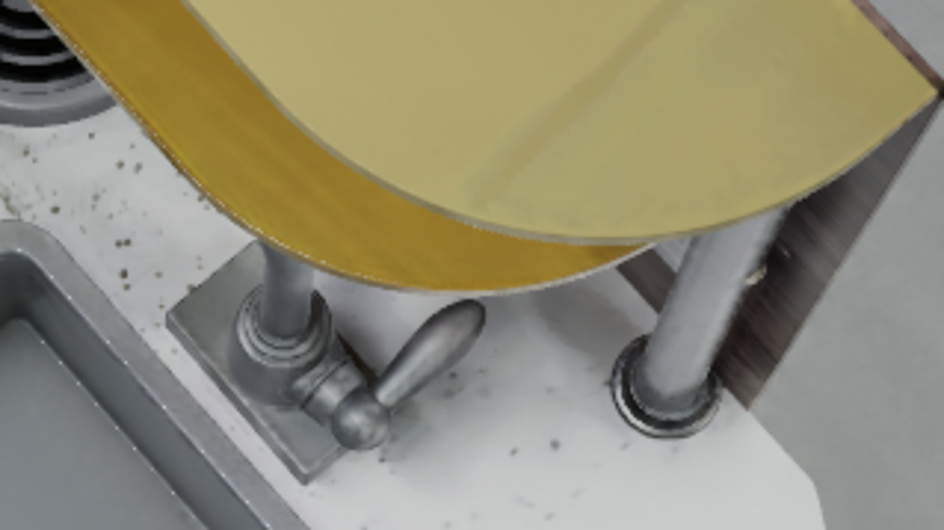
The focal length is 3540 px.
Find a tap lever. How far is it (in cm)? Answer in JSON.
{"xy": [403, 377], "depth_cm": 141.2}
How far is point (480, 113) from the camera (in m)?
1.058
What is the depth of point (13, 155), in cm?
149.4
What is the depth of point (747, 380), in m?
1.434
